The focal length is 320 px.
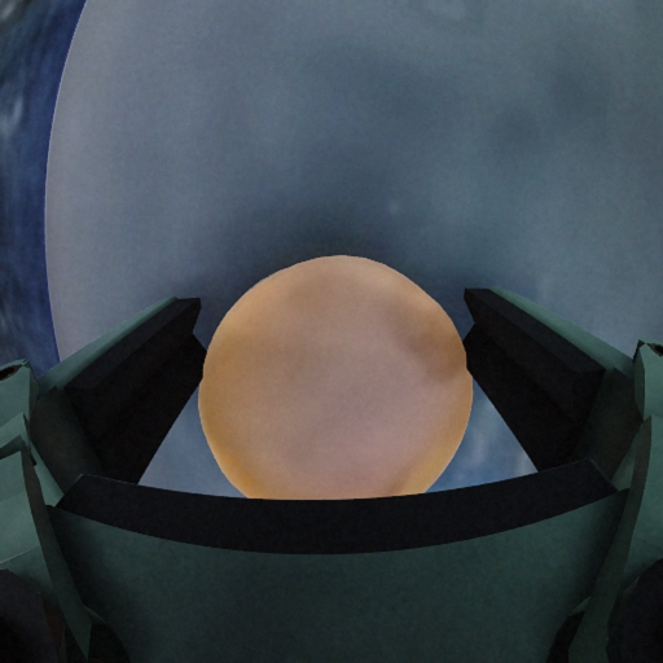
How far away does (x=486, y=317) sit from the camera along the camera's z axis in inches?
2.88

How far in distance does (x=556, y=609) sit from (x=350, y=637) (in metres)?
0.013

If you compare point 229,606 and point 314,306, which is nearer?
point 229,606

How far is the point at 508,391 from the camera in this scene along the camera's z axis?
64 mm

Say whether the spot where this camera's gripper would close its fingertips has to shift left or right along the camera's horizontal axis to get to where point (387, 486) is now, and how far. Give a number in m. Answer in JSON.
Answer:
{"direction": "right", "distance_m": 0.018}

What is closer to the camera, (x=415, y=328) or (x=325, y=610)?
(x=325, y=610)

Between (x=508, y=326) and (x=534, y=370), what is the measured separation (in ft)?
0.037

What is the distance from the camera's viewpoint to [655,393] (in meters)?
0.024

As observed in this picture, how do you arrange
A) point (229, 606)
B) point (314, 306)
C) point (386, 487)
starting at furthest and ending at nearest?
point (386, 487) > point (314, 306) > point (229, 606)

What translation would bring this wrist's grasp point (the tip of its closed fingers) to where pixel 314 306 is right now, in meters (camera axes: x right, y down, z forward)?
(-0.005, 0.000, -0.025)

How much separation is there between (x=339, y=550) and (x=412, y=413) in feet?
0.241

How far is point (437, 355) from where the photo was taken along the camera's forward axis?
0.083 meters

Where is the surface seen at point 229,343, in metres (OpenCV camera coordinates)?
(-0.026, 0.003, 0.081)

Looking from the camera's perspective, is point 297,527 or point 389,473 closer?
point 297,527

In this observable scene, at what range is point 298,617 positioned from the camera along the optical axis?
0.54 inches

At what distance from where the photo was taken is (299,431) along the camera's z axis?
0.294ft

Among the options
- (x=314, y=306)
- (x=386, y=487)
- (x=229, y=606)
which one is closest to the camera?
(x=229, y=606)

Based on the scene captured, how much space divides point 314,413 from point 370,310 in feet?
0.107

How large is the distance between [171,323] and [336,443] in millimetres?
57

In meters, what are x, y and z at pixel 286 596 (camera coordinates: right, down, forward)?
(-0.003, 0.016, 0.015)

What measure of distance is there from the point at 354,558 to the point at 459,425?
85mm

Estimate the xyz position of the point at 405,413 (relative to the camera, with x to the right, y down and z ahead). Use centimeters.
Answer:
(2.1, 2.3, 8.8)

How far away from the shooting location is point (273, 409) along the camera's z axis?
0.284 feet

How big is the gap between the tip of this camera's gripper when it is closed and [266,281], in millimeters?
28

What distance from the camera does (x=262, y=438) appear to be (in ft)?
0.298

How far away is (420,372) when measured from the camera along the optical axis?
84 mm
